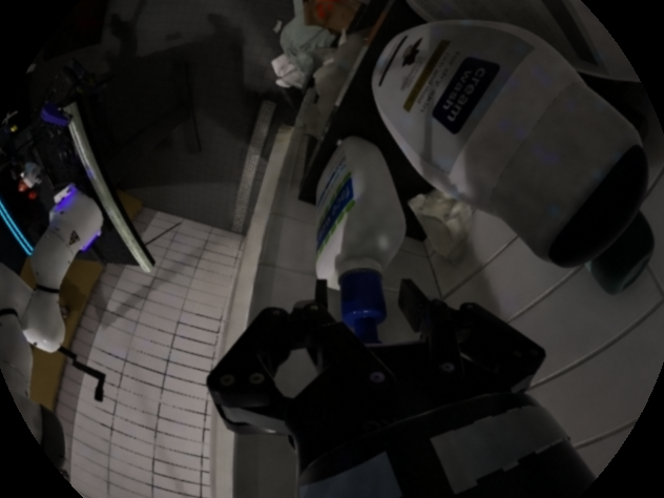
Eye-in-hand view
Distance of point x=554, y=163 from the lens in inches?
approx. 1.6 in
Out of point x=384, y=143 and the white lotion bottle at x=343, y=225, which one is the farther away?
point x=384, y=143
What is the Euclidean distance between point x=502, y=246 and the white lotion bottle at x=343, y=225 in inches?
approx. 7.6 in
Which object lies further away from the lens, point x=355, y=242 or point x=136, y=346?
point x=136, y=346
